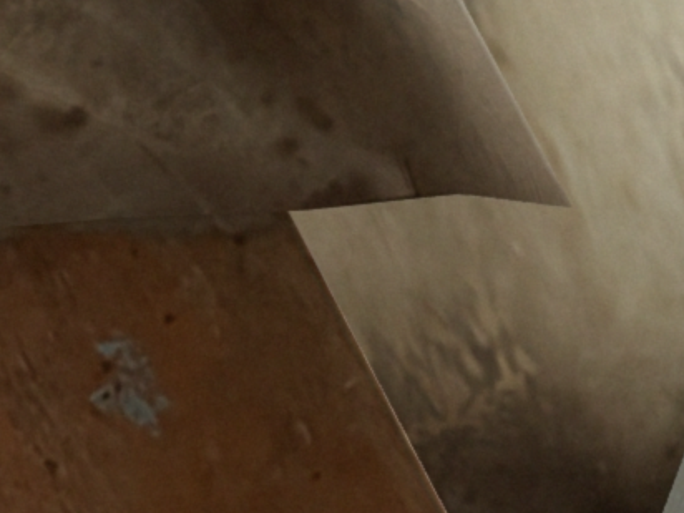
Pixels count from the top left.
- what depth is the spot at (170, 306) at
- 11.3 inches
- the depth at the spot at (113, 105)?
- 11.0 inches
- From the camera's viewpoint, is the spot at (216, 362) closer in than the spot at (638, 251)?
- Yes
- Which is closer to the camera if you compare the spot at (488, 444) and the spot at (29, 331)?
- The spot at (29, 331)
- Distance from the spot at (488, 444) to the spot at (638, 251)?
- 7.3 inches
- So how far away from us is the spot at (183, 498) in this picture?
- 11.4 inches
